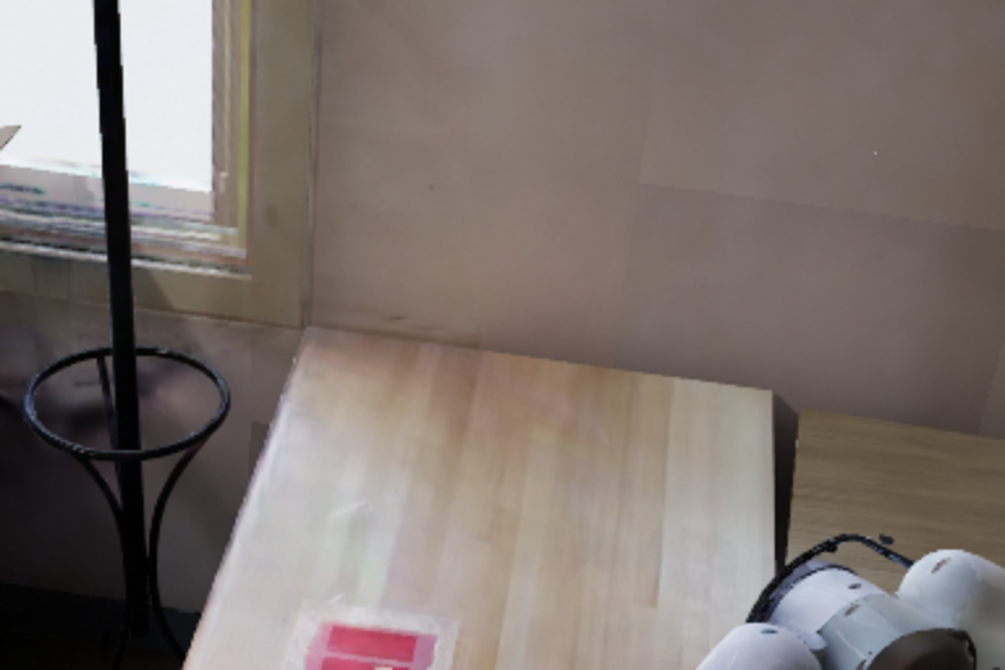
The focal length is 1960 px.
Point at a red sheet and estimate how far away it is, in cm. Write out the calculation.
Pixel: (325, 652)
Edge pixels: (288, 646), (450, 669)
Size in pixels = √((450 − 288)² + (669 − 646)²) = 164 px
Real size ≈ 21.0 cm
Depth = focal length × real size ÷ size in pixels = 1960 × 21.0 ÷ 164 = 251.0 cm
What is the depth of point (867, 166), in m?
2.871
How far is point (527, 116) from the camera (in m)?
2.904
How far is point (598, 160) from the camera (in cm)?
292.9
